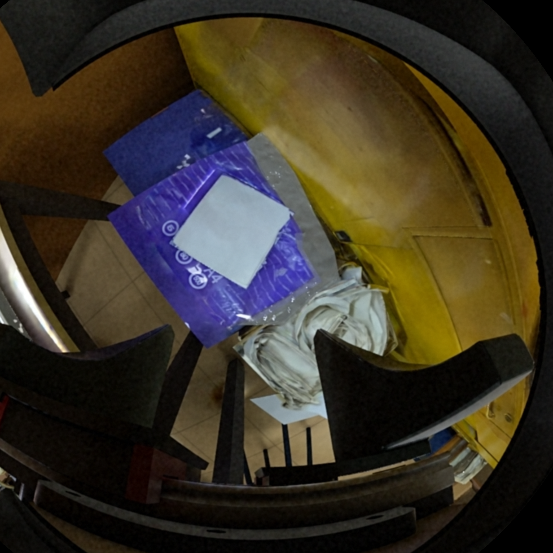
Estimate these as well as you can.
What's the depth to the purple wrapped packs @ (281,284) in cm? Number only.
56.5

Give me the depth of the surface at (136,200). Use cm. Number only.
51.1

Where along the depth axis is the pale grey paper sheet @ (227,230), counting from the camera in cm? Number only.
53.4

